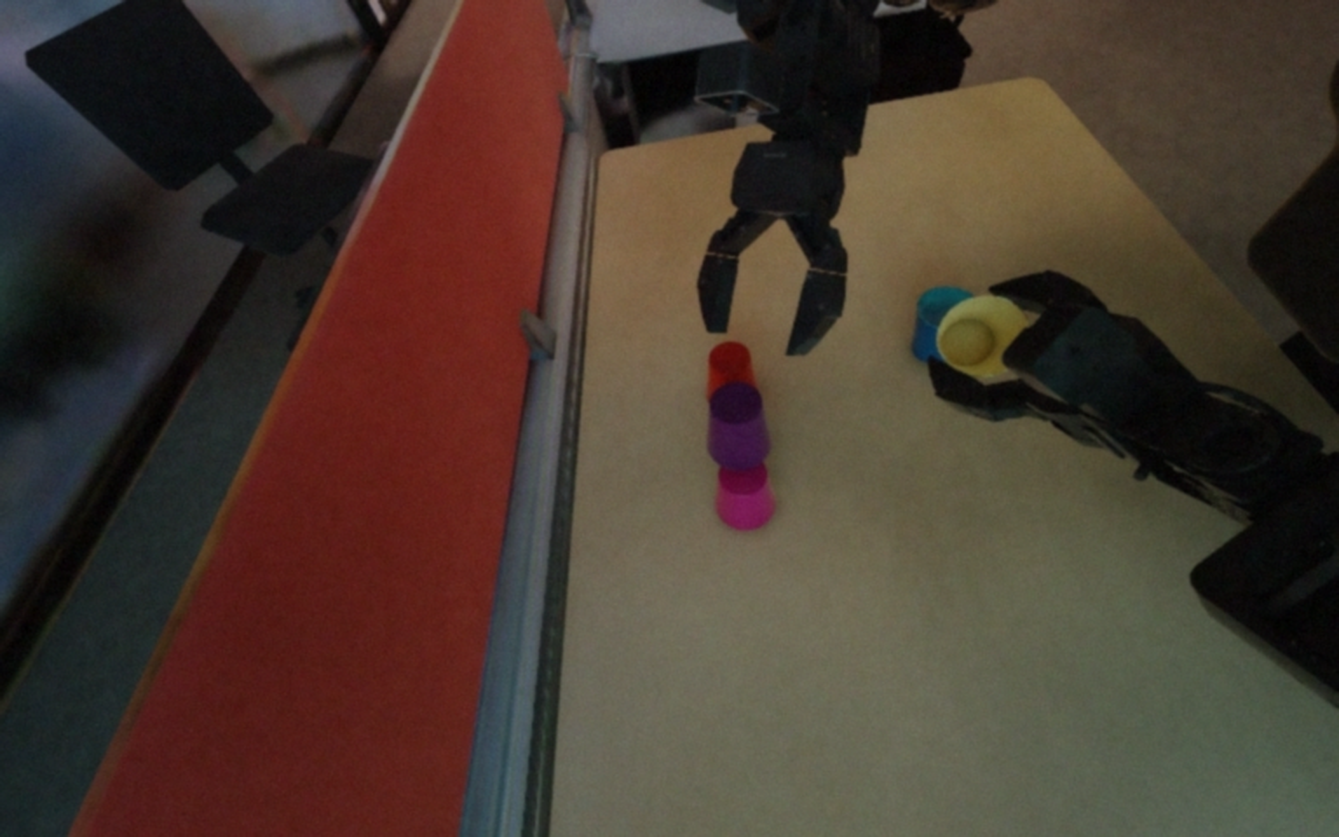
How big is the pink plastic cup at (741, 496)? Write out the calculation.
Physical size: about 7.3 cm
Endpoints: (714, 496), (775, 496)
Size in the image = 775 - 714 = 61 px
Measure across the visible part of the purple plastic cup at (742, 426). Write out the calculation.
Physical size: about 6.5 cm
Endpoints: (707, 426), (768, 426)
Size in the image = 768 - 707 = 61 px
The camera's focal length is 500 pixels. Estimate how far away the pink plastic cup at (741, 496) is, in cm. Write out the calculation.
Distance = focal length * physical size / size in the image = 500 * 7.3 / 61 = 59.8 cm
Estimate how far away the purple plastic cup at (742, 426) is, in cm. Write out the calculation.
Distance = focal length * physical size / size in the image = 500 * 6.5 / 61 = 53.3 cm
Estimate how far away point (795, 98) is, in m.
0.366
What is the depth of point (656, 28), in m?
1.305
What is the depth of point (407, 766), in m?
0.382
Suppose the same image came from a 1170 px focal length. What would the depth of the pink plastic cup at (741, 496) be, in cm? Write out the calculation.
Distance = focal length * physical size / size in the image = 1170 * 7.3 / 61 = 140.0 cm
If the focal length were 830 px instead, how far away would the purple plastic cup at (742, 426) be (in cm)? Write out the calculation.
Distance = focal length * physical size / size in the image = 830 * 6.5 / 61 = 88.4 cm
